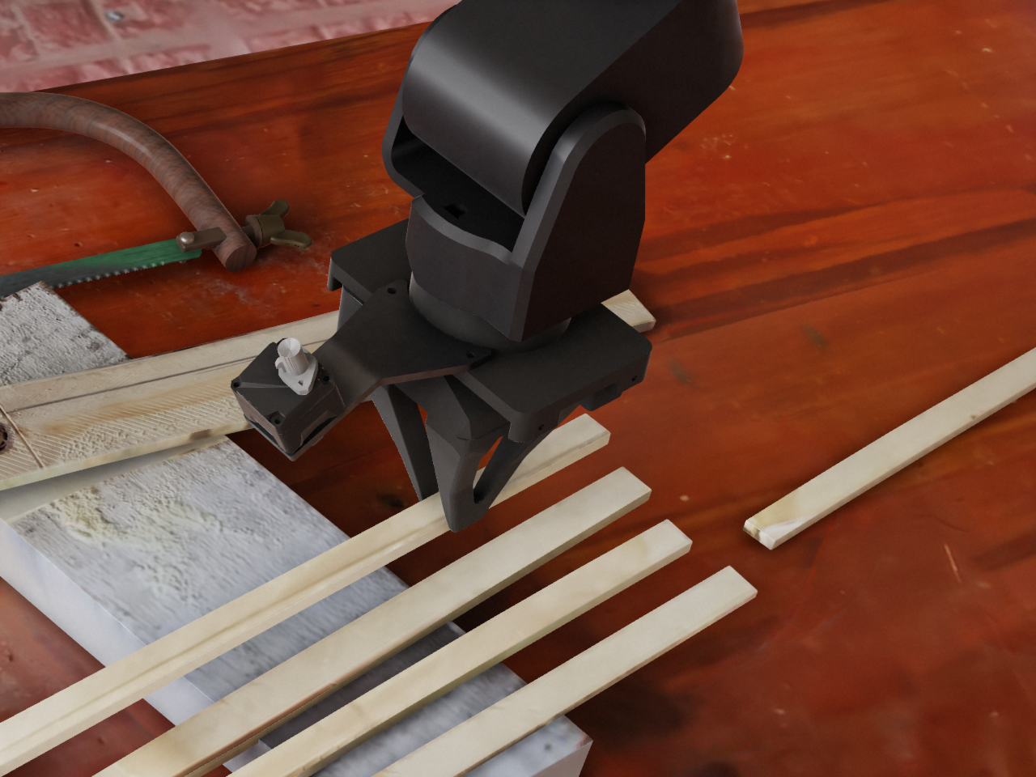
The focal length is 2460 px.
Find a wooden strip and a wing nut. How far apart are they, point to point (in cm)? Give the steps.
Wooden strip: pixel (232, 618), depth ≈ 84.7 cm
Wing nut: pixel (273, 214), depth ≈ 107.0 cm
Offset across the image ≈ 15.6 cm
Depth offset = 107.0 - 84.7 = 22.3 cm
Total distance = sqrt(offset across the image^2 + depth offset^2) = sqrt(15.6^2 + 22.3^2) = 27.2 cm
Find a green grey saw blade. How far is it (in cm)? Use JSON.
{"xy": [94, 272], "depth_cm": 102.2}
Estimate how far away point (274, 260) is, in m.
1.067
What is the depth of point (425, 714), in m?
0.871
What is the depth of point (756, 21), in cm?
127.3
